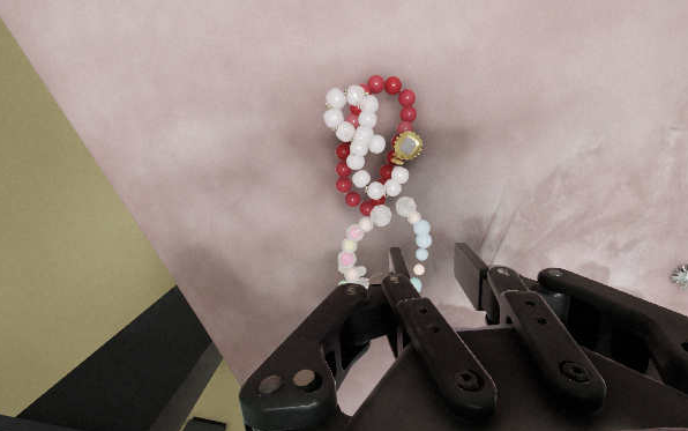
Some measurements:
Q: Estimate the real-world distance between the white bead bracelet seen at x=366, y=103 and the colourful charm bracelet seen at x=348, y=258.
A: 0.092 metres.
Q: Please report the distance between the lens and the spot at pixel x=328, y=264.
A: 0.199 metres.
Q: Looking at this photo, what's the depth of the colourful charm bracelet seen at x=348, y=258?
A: 0.183 metres.
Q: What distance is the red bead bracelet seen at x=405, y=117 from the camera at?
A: 0.161 metres.
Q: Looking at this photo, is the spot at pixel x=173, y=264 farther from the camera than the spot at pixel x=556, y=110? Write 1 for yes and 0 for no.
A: 1
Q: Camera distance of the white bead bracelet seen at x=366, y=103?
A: 0.153 metres.
